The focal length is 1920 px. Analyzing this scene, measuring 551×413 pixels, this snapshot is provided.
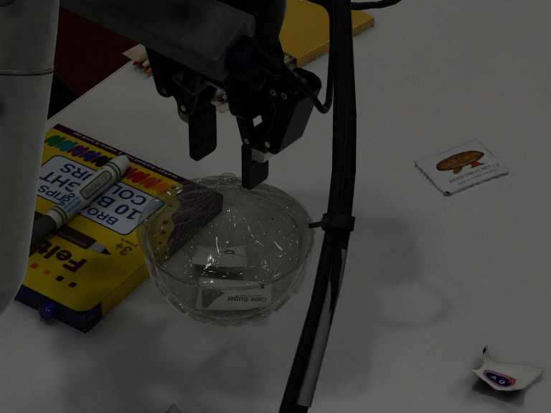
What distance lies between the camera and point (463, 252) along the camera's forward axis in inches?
56.40

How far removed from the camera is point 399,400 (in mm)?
1310

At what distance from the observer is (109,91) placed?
158.8 cm

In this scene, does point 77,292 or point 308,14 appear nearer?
point 77,292

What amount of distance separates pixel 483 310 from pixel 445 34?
0.356 metres

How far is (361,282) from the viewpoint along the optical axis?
4.607ft

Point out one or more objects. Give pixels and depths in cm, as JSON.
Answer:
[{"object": "clear round glassware", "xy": [195, 230], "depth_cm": 132.7}, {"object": "curled sugar packet", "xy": [510, 378], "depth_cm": 132.7}]

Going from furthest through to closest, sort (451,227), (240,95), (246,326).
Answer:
1. (451,227)
2. (246,326)
3. (240,95)

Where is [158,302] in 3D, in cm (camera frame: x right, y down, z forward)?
(-8.5, 6.9, 138.5)

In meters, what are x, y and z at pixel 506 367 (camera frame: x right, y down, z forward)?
(0.161, 0.112, 1.334)

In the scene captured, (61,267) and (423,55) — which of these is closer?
(61,267)

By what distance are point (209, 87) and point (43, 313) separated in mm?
205

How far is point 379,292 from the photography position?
1.396 metres

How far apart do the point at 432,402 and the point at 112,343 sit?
0.751ft

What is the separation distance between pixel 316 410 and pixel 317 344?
0.695m

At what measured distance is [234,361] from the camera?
1.338 m

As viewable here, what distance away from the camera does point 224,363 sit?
1.336 m

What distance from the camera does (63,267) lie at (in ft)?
4.548
